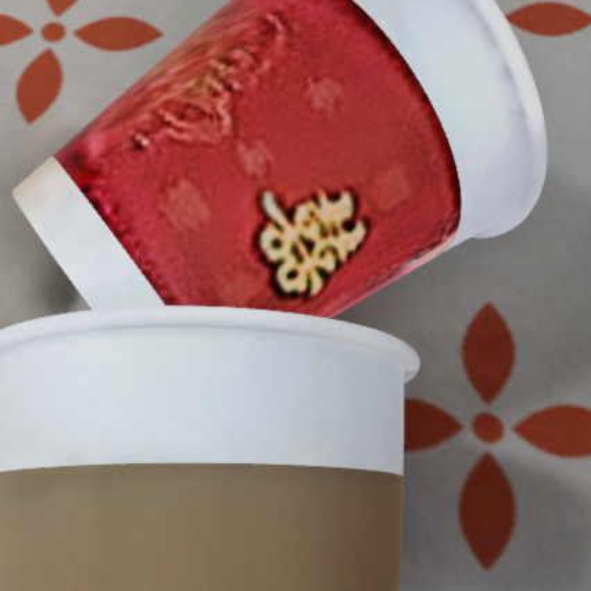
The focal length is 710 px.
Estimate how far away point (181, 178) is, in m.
0.114
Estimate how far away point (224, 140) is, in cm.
11.4
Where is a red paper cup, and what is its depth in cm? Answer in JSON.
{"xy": [415, 68], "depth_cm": 11.3}
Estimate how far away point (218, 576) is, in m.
0.088
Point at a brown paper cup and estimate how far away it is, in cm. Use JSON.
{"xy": [167, 588], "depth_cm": 8.8}
